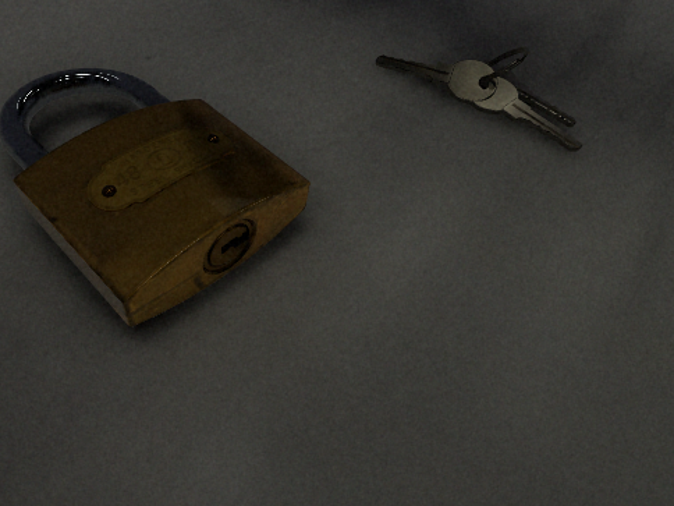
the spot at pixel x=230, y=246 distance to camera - 96 millimetres
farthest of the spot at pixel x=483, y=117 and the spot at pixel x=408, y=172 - the spot at pixel x=483, y=117
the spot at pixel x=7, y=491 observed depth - 71 millimetres
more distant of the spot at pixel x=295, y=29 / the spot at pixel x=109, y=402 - the spot at pixel x=295, y=29
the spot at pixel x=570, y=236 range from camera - 134 millimetres
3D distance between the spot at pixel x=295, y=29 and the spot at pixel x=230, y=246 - 119 millimetres
